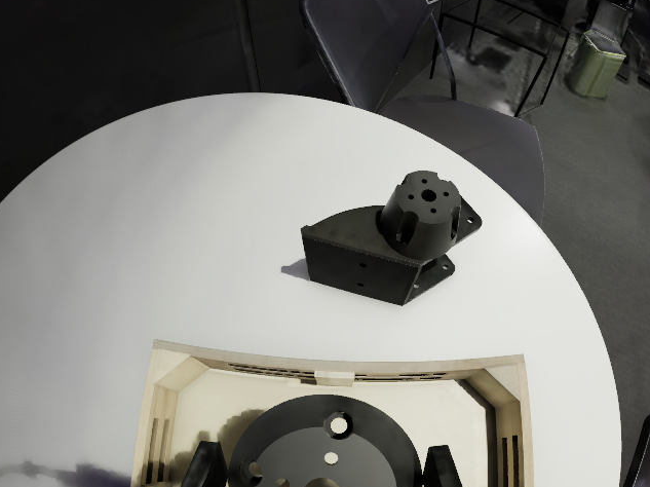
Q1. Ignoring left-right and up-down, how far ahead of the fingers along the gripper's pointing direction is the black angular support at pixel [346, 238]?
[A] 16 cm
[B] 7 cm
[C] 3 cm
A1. A

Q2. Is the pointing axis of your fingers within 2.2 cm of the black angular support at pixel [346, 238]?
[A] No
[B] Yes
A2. A

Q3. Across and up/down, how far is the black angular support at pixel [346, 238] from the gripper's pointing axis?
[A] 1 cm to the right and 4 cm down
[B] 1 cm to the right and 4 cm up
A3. B

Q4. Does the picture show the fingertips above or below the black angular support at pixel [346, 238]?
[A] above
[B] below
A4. B

